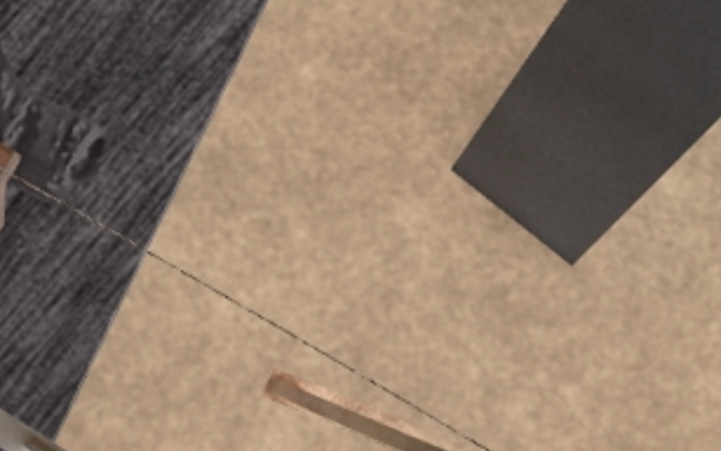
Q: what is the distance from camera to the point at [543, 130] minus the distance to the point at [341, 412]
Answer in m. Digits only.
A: 0.80
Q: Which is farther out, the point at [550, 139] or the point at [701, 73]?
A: point at [550, 139]
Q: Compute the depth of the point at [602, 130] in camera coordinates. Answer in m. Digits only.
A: 2.43
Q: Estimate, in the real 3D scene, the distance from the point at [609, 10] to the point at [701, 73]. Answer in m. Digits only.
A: 0.08
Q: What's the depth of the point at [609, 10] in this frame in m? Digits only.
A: 2.21
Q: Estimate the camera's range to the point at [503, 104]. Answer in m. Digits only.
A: 2.54
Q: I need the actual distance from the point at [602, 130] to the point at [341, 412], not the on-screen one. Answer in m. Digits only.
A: 0.76
